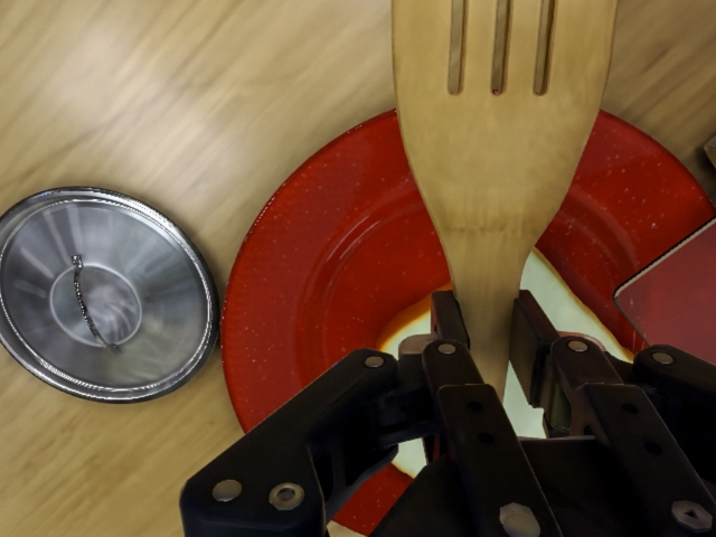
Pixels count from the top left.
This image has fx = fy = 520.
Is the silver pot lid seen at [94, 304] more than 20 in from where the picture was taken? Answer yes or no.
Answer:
no
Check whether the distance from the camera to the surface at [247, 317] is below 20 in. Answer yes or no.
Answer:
yes
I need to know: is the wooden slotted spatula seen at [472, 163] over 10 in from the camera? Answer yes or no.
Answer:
no
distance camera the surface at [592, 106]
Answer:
Estimated at 5.6 in.
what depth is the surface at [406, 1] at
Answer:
Estimated at 5.4 in.
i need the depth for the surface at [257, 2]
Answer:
Around 9.0 in.
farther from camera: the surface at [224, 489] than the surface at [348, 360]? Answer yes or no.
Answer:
no
